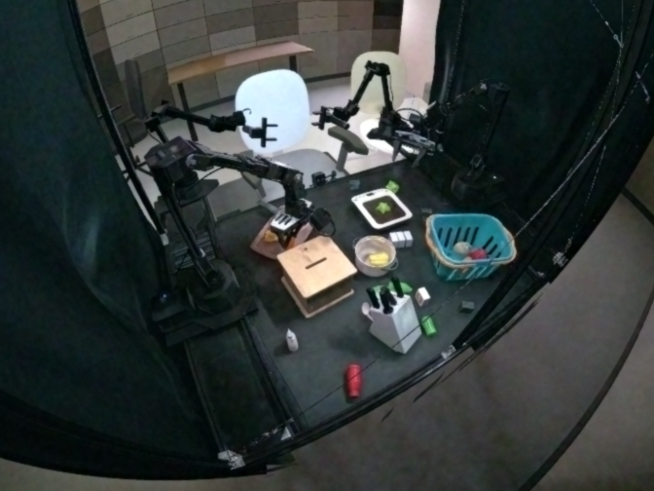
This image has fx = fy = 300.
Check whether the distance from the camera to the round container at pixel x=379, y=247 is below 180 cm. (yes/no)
yes

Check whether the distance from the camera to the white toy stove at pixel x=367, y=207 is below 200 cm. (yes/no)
yes

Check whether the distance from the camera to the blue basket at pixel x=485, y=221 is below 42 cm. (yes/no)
no

